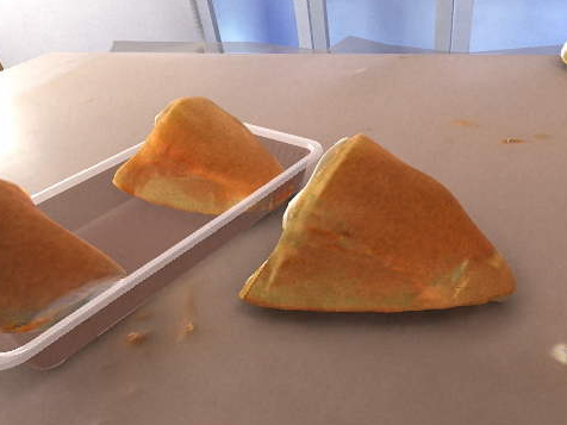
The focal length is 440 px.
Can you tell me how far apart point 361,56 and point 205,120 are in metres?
0.304

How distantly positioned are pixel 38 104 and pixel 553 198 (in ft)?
1.821

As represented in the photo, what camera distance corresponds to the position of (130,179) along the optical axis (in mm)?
306

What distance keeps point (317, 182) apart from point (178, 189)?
133 mm

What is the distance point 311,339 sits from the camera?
0.197 meters

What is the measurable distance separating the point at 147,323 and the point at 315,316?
0.084 meters

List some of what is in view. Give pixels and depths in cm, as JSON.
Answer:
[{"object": "golden pastry", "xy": [209, 180], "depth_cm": 27.2}]

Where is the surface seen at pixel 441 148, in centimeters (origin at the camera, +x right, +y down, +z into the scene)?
(11.6, -4.7, 32.0)

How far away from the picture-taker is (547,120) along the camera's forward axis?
33.0 cm

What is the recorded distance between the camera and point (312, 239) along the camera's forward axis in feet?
0.601

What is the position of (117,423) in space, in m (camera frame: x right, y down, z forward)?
(-0.067, 0.085, 0.179)

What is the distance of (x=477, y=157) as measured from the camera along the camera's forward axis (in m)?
0.302

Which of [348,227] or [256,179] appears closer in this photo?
[348,227]

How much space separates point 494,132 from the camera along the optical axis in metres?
0.327

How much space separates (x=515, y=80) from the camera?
0.402 m

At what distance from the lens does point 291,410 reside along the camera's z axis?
0.171 meters

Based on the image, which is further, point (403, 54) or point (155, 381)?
point (403, 54)

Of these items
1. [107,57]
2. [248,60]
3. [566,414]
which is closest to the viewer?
[566,414]
